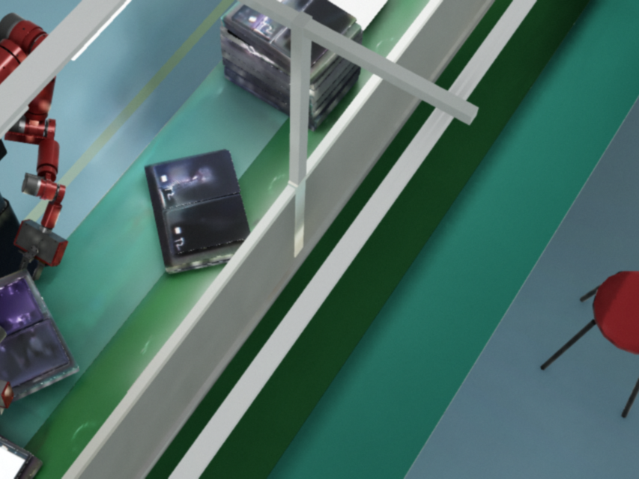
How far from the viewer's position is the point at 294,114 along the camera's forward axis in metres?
2.474

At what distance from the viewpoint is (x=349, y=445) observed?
296.1 cm

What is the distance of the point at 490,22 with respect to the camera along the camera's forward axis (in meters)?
3.687

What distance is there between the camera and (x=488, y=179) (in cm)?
338.5

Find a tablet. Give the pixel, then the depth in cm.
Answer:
(221, 216), 322.1 cm

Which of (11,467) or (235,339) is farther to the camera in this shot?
(235,339)

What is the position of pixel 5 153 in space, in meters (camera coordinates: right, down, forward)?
(-0.952, -0.262, 3.064)

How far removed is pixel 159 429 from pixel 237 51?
127.3cm

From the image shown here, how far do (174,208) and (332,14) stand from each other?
0.808m

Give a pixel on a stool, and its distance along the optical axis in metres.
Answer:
[629, 331], 3.471 metres

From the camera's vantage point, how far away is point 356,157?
10.485 ft

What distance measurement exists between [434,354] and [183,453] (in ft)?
2.657

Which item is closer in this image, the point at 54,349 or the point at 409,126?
the point at 54,349

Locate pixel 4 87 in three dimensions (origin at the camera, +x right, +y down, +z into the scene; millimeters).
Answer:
(-657, -319, 2111)

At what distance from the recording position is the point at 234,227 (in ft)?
10.516

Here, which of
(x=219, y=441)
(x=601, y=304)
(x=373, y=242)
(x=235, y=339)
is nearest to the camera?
(x=219, y=441)

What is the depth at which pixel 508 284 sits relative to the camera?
10.538ft

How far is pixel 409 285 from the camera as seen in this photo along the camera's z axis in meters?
3.200

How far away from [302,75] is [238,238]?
37.95 inches
